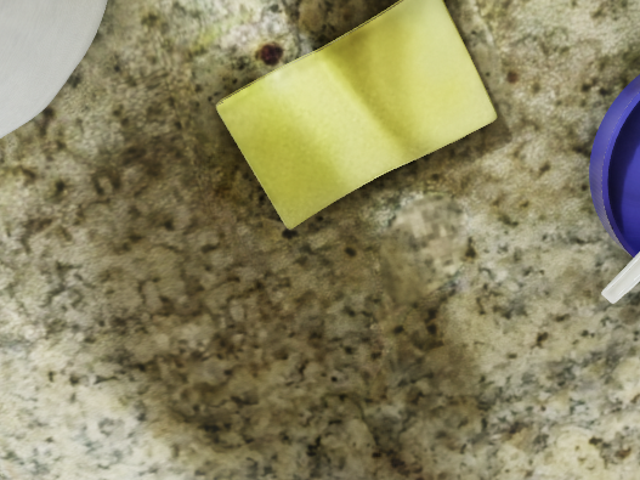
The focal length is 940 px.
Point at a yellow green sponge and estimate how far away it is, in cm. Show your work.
Location: (385, 77)
Edges: (250, 165), (467, 49)
Size in the image = sqrt((467 - 250)^2 + (165 - 49)^2) = 246 px
True size ≈ 11.4 cm
Depth = focal length * true size / size in the image = 940 * 11.4 / 246 = 43.6 cm
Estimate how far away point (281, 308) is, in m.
0.491
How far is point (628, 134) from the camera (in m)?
0.454
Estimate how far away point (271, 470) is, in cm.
51.9
